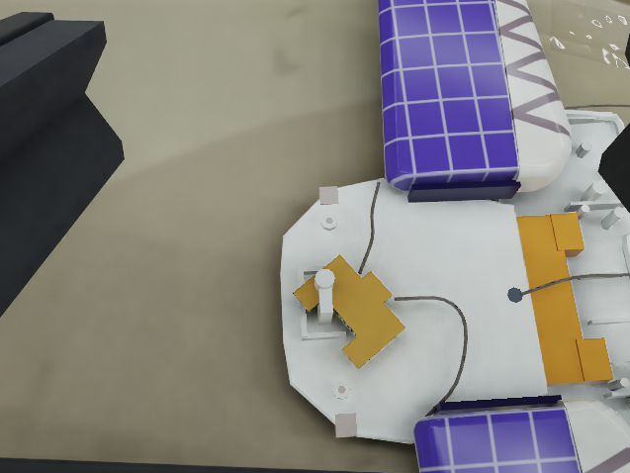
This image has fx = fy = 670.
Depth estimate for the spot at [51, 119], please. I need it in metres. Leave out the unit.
0.09

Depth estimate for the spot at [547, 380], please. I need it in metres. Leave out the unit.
0.17

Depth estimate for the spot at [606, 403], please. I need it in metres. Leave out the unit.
0.17

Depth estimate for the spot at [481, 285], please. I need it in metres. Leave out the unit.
0.17

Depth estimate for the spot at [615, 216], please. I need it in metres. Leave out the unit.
0.18

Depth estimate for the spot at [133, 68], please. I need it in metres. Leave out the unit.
0.21

